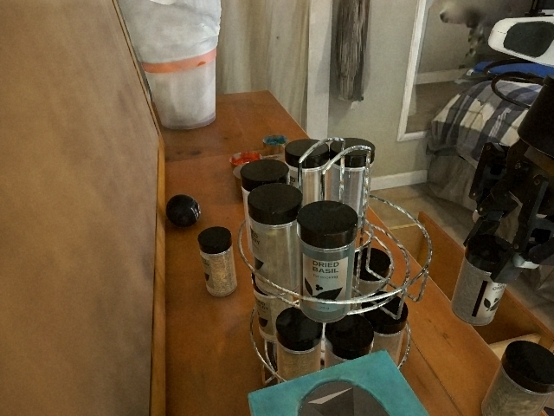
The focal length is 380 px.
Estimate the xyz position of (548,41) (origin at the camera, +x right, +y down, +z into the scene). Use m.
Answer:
(0.192, -0.118, 0.272)

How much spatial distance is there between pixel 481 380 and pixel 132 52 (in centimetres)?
85.2

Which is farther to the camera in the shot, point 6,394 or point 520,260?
point 520,260

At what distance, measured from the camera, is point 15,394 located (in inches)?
7.02

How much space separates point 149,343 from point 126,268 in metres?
0.084

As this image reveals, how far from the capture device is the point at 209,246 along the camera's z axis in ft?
1.584

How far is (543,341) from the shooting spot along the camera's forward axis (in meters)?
0.618

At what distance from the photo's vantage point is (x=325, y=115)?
2.109 metres

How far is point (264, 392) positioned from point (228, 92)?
1.620 metres

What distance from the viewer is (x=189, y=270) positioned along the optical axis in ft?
1.902

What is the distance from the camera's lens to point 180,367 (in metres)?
0.442

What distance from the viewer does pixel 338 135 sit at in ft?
7.260

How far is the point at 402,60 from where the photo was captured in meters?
2.070

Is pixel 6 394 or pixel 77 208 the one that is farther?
pixel 77 208

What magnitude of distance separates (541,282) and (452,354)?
1556mm

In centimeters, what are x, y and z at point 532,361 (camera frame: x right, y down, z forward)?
(22.1, 13.3, 33.2)

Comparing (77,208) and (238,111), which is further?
(238,111)
